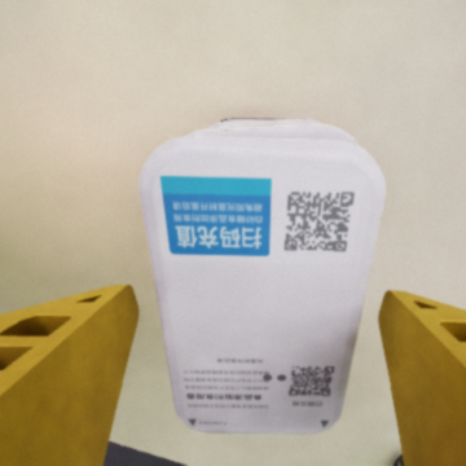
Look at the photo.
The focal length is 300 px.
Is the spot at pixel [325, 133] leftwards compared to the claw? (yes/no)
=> no
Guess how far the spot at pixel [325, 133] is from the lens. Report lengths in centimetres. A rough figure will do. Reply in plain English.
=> Roughly 8 cm from the viewpoint.
